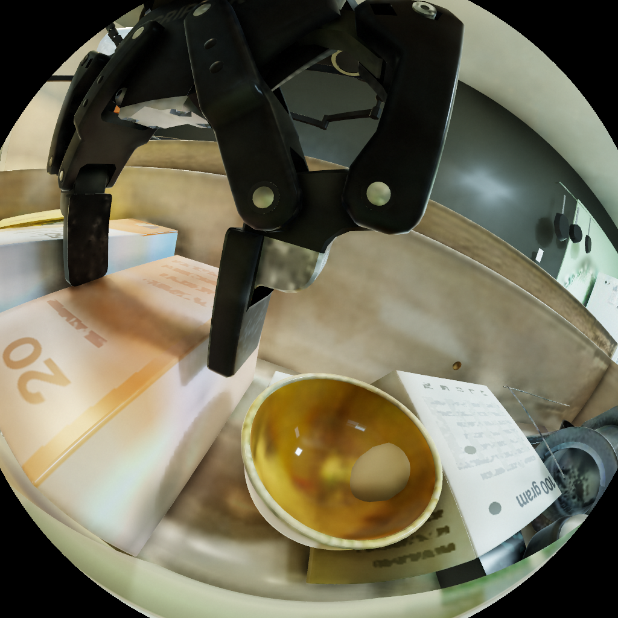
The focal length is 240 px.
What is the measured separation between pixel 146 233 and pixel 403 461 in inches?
6.87

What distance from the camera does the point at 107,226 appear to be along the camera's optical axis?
0.073 meters

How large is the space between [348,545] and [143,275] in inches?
5.05

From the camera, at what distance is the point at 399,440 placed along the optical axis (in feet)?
0.287

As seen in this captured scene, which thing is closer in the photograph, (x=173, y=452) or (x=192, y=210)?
(x=173, y=452)

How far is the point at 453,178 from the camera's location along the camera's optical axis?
4.530ft

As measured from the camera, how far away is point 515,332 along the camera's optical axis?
14.2cm

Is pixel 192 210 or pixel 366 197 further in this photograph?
pixel 192 210

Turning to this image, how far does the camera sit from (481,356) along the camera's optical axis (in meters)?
0.153

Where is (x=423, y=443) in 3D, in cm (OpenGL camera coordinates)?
(4.6, -5.4, -7.7)

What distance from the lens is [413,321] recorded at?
0.152m

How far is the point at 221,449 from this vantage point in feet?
0.324

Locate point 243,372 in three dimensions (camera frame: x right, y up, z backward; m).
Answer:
(-0.036, -0.035, -0.125)

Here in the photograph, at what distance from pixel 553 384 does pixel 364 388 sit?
248 millimetres

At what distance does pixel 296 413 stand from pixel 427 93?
0.110 metres

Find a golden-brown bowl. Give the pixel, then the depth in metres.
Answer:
(291, 474), 0.080 metres

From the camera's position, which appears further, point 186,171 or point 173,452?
point 186,171

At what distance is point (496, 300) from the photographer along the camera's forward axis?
0.449ft
